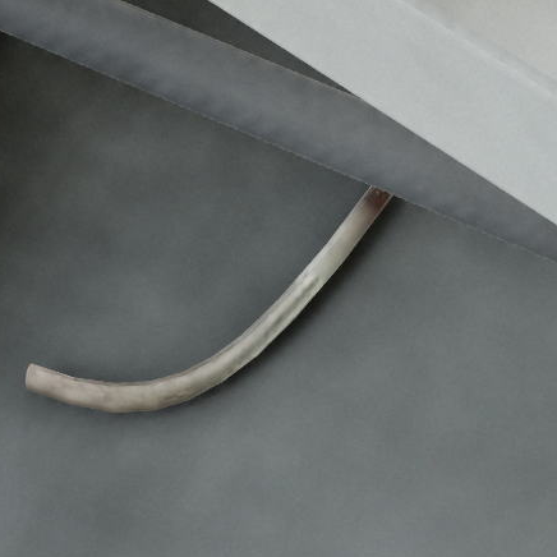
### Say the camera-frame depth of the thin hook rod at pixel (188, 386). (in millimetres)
340 millimeters

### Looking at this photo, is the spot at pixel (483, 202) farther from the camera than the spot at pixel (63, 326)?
no

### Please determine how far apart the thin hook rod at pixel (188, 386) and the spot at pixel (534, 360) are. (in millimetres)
60 millimeters

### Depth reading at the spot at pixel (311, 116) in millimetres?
304 millimeters

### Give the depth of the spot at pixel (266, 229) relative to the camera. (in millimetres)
365 millimeters

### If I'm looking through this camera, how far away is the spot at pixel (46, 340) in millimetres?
351 millimeters

